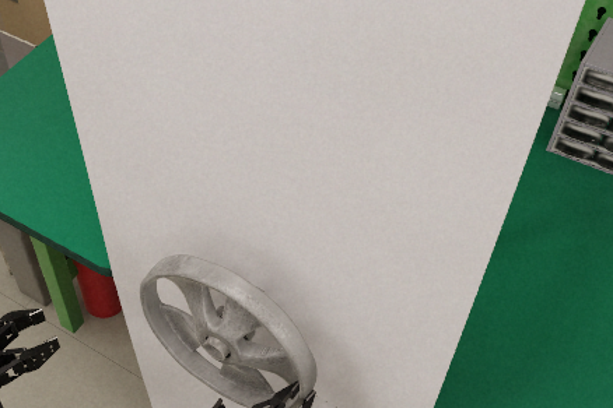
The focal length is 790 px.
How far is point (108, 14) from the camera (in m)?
0.950
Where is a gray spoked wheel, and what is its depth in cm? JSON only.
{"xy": [164, 323], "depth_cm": 125.2}
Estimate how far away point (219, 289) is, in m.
1.039
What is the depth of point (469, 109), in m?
0.735
